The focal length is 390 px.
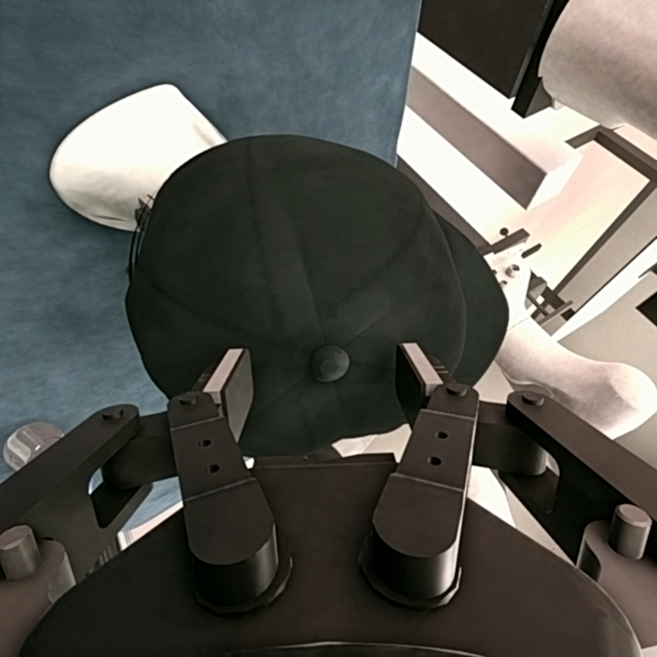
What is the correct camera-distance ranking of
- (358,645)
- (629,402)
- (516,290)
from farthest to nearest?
(516,290), (629,402), (358,645)

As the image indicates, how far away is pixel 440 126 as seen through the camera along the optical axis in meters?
0.760

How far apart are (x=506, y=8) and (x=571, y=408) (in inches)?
23.30

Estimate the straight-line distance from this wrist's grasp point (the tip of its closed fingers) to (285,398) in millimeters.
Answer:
24

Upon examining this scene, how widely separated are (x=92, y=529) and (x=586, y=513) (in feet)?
0.345

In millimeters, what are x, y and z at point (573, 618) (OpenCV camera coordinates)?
(32, 38, 52)

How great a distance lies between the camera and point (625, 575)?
0.064 metres

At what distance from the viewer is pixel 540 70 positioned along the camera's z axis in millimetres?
424

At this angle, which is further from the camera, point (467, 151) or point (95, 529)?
point (467, 151)

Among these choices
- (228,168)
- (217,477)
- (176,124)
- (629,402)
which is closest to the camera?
(217,477)

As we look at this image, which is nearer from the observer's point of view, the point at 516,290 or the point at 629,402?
the point at 629,402

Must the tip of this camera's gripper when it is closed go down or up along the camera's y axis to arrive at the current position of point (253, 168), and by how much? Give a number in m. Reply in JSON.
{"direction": "up", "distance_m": 0.087}

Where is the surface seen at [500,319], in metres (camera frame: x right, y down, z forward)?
(0.124, -0.007, 0.283)

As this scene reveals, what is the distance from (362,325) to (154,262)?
9.8 cm

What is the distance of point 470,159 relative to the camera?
732mm

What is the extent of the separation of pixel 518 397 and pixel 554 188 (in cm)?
70.0

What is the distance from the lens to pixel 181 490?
0.068 m

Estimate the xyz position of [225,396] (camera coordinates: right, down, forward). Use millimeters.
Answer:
(-30, 20, 116)

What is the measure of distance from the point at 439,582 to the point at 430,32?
64.4 cm

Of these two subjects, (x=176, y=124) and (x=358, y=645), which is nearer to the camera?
(x=358, y=645)

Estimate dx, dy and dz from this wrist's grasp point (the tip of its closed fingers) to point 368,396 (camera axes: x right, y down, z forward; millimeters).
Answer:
(19, 12, 15)

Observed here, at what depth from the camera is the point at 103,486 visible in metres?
0.105

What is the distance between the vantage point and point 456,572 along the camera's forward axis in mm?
57

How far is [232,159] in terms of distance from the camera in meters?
0.182

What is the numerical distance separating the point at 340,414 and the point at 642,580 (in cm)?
11.8

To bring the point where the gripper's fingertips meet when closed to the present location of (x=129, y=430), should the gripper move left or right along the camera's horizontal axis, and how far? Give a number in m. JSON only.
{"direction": "left", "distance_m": 0.048}

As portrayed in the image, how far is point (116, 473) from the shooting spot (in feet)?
0.332
